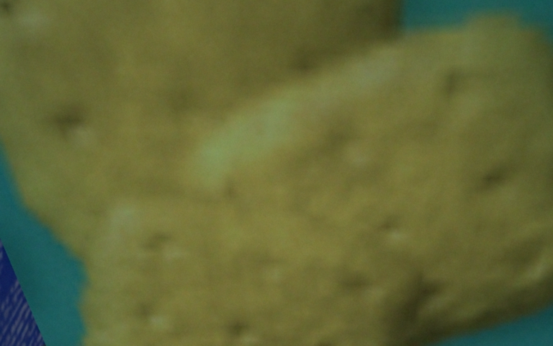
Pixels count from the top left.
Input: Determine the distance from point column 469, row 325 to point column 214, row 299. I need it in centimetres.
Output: roughly 3.6 centimetres
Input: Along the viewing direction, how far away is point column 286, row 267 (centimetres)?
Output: Depth: 6.5 centimetres.
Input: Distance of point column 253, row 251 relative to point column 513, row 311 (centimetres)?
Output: 3.7 centimetres
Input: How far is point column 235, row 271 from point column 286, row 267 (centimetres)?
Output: About 0.7 centimetres apart.
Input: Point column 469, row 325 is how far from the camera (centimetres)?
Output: About 6.9 centimetres from the camera.
